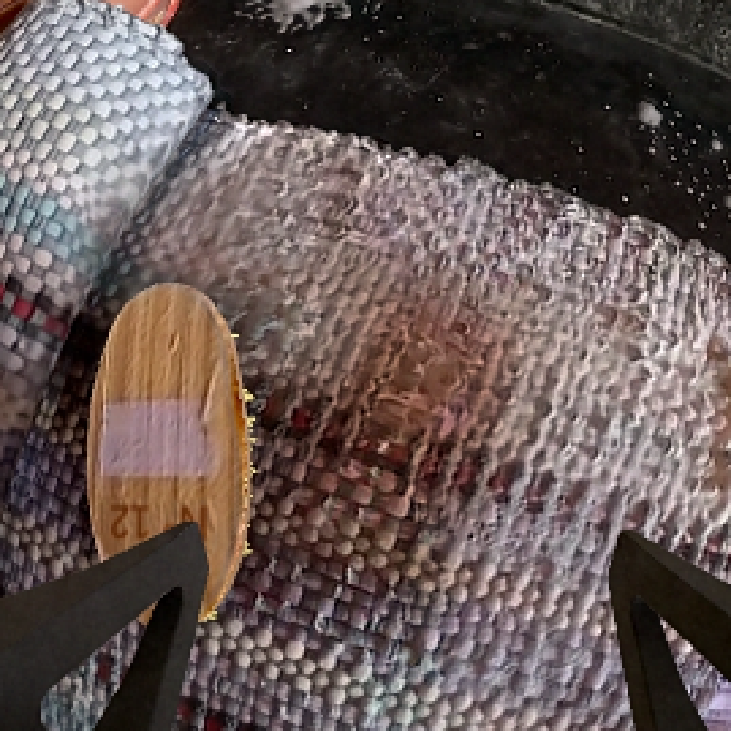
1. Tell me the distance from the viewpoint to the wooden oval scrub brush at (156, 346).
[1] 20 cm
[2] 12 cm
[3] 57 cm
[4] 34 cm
[1] 20 cm
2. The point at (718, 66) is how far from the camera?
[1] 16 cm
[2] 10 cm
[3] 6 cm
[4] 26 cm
[4] 26 cm
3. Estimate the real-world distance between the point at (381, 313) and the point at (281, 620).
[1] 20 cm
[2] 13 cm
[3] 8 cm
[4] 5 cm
[2] 13 cm
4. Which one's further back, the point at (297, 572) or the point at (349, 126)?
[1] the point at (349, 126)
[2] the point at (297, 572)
[1] the point at (349, 126)
